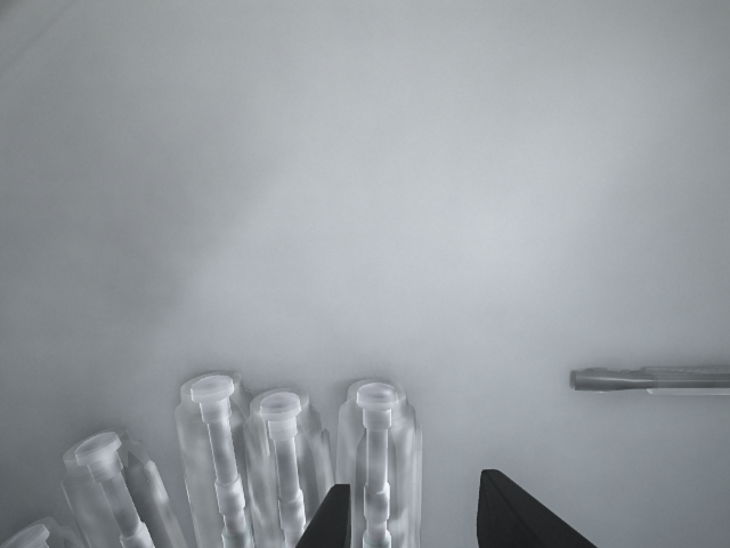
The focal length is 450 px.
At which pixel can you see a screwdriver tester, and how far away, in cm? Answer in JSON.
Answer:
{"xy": [99, 496], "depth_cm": 9.1}

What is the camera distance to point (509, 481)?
0.071 meters

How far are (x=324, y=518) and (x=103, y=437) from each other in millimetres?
61

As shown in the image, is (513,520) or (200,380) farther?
(200,380)

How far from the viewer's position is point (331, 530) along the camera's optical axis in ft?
0.201

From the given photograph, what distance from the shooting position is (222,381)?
95mm

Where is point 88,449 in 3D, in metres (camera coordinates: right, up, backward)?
(-0.058, -0.037, -0.094)

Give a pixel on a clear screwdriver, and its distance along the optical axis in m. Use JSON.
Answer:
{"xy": [716, 385], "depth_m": 0.098}

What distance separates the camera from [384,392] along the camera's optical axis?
9.4 centimetres

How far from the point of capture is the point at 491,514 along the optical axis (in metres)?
0.072

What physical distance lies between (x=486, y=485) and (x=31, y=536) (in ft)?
0.328

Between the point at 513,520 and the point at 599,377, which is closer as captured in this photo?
the point at 513,520

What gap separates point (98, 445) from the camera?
3.73 inches

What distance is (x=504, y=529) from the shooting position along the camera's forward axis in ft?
0.213

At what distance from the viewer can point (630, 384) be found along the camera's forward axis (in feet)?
0.331

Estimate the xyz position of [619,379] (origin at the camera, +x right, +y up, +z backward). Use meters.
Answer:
(0.058, -0.024, -0.101)

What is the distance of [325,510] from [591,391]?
0.068m

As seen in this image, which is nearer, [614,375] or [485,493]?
[485,493]
